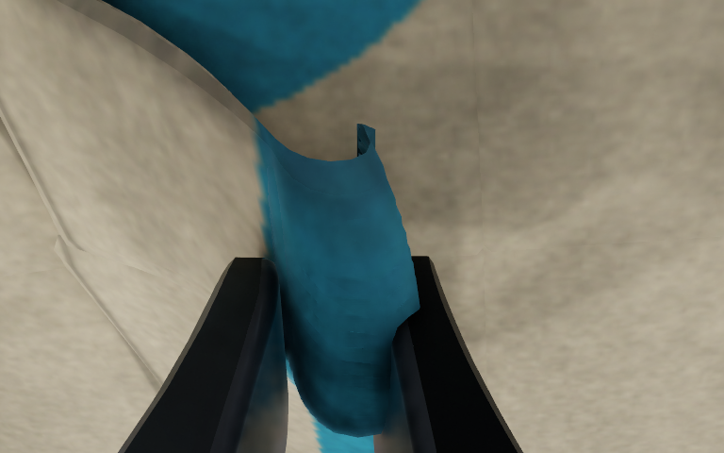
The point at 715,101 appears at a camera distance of 4.4in.
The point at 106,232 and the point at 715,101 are 3.8in apart.
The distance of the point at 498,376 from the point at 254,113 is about 3.2in.
